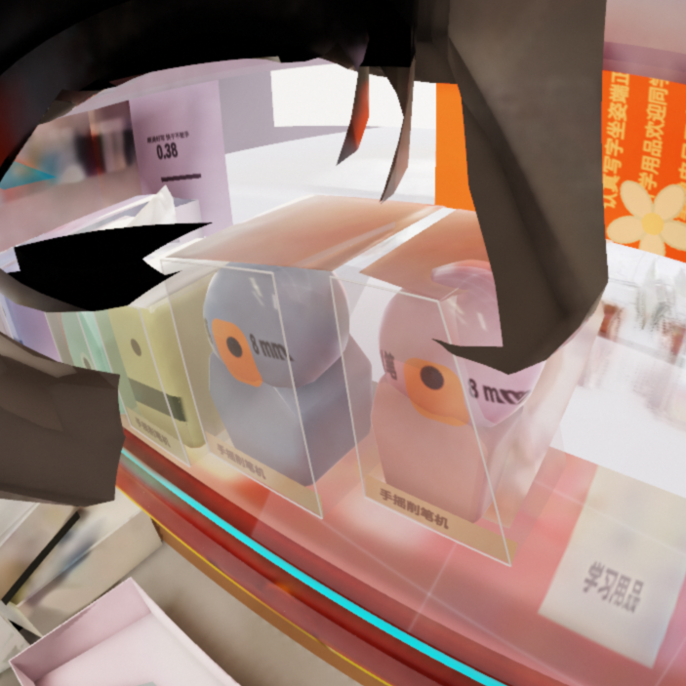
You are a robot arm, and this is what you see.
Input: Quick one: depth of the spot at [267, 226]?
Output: 23.3 centimeters
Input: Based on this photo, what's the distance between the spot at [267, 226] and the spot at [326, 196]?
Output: 6.5 centimeters
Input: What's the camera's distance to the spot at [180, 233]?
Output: 1.7 centimeters
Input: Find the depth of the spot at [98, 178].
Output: 77.4 centimeters
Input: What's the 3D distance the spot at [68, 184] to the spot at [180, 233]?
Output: 88.7 centimeters
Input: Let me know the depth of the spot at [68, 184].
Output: 73.4 centimeters
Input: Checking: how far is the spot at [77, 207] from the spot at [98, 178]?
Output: 6.1 centimeters
